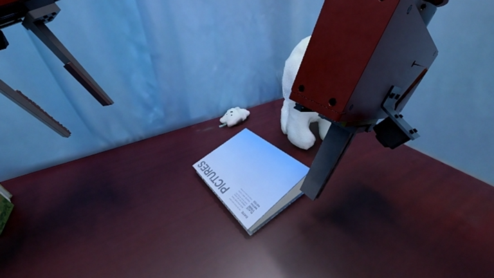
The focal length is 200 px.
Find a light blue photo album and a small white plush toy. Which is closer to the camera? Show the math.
Light blue photo album: pixel (240, 172), depth ≈ 31.5 cm
Small white plush toy: pixel (231, 114), depth ≈ 48.6 cm
Depths: 31.5 < 48.6
Answer: light blue photo album
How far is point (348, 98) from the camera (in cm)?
12.2
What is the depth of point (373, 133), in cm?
43.5
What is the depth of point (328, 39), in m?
0.128
